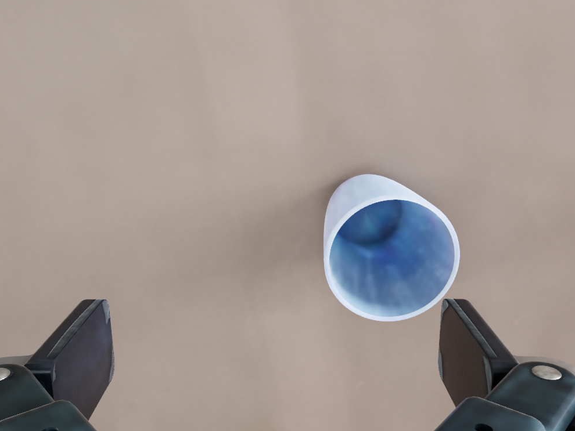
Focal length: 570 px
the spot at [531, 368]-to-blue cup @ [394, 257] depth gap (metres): 0.299
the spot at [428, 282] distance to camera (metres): 0.353
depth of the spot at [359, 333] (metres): 0.461
